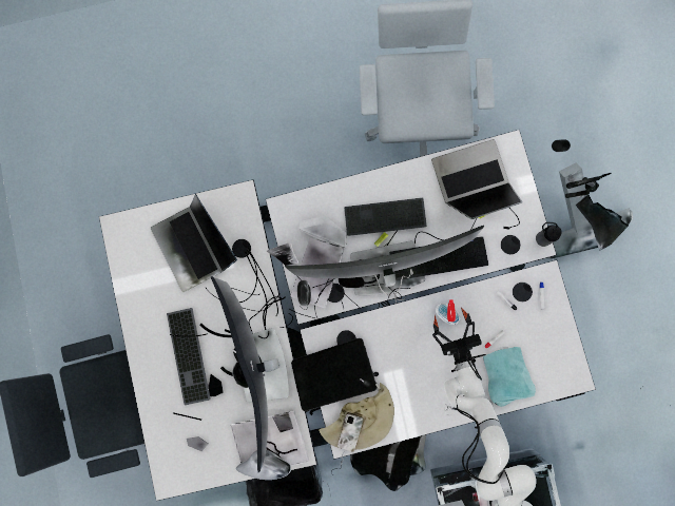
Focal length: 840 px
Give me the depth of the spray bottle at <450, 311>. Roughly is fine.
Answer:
Approx. 12 ft
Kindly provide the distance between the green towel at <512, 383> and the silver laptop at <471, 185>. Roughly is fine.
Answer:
Approx. 3 ft
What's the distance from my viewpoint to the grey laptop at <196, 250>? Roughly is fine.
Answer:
Approx. 13 ft
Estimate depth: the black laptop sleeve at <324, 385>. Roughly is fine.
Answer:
Approx. 12 ft
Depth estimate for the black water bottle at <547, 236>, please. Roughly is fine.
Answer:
Approx. 12 ft
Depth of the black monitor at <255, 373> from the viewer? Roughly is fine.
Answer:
Approx. 11 ft
